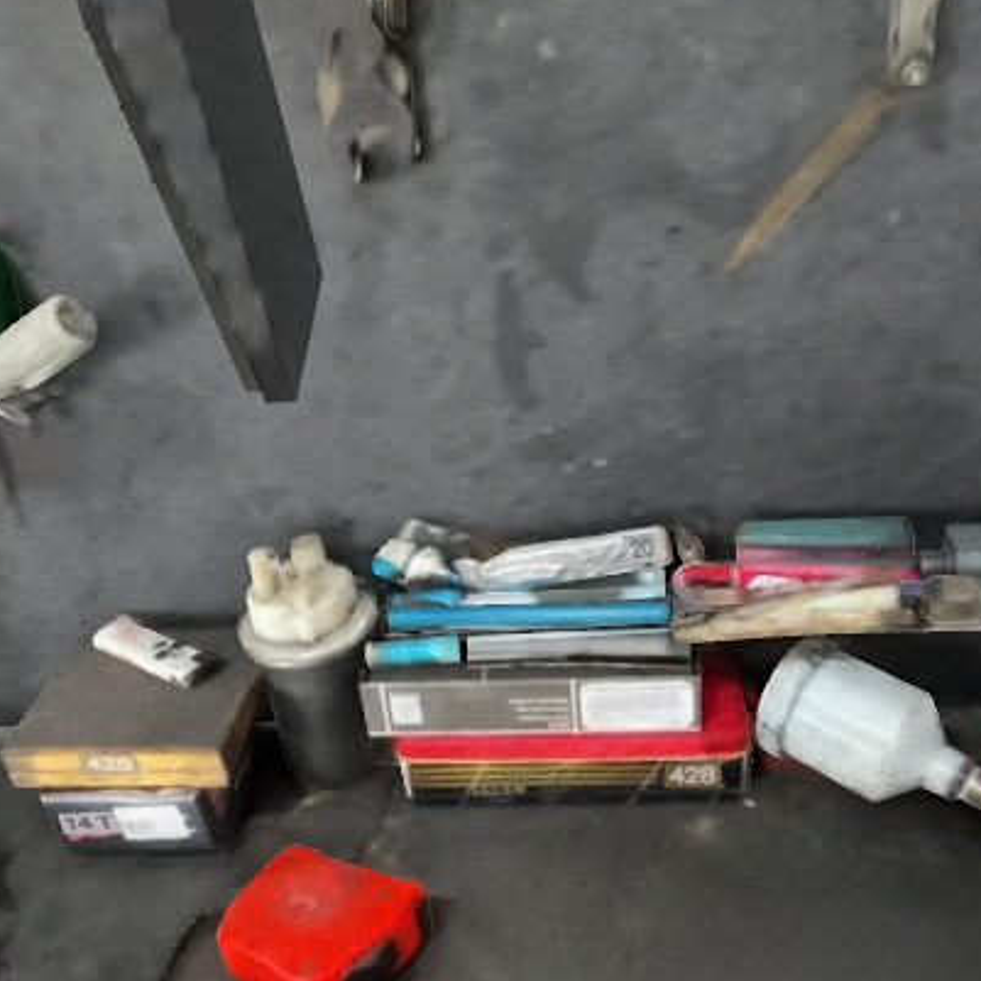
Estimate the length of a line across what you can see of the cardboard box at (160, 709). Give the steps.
Actual size ≈ 11.3 cm
Edge pixels: (29, 709), (253, 709)
Size in pixels = 253 - 29 = 224 px
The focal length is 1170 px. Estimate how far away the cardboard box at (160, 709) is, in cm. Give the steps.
Distance = focal length × actual size / size in pixels = 1170 × 11.3 / 224 = 59.0 cm
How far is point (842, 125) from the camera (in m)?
0.43
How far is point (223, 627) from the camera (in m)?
0.61
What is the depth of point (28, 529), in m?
0.59
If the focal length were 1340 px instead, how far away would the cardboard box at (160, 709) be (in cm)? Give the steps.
Distance = focal length × actual size / size in pixels = 1340 × 11.3 / 224 = 67.6 cm
